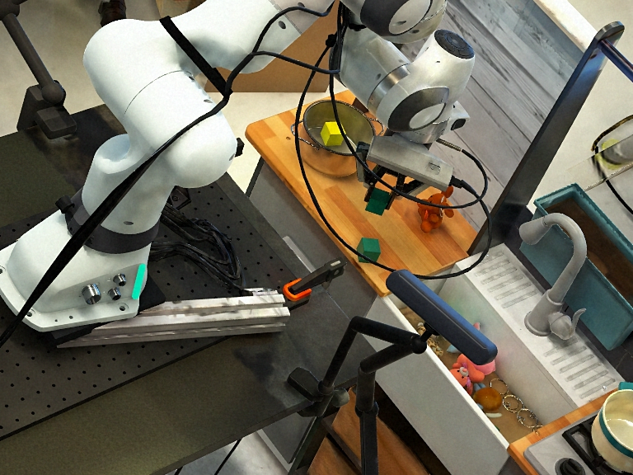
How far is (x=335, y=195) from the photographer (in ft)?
10.47

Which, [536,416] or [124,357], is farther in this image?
[536,416]

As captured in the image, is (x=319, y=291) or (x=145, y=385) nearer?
(x=145, y=385)

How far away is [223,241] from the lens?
9.256ft

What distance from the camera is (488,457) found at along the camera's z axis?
9.851 feet

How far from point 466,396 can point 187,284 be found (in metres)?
0.52

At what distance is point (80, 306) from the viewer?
259.6 centimetres

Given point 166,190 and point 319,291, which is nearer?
point 166,190

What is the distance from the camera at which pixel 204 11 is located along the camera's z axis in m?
2.39

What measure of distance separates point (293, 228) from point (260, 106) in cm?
94.3

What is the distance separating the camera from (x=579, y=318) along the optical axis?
3.15 m

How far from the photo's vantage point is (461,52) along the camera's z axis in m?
2.84

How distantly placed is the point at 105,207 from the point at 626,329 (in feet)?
3.30

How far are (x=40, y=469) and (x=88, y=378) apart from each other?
161 millimetres

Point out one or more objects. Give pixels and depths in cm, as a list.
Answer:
- faucet [533,231]: 305.4 cm
- green block [382,200]: 307.9 cm
- orange toy [483,394]: 309.5 cm

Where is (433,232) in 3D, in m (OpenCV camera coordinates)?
(0.196, -0.009, 3.206)

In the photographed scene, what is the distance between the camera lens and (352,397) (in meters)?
3.25

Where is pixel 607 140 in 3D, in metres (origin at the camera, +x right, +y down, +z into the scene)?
(0.674, -0.225, 4.424)
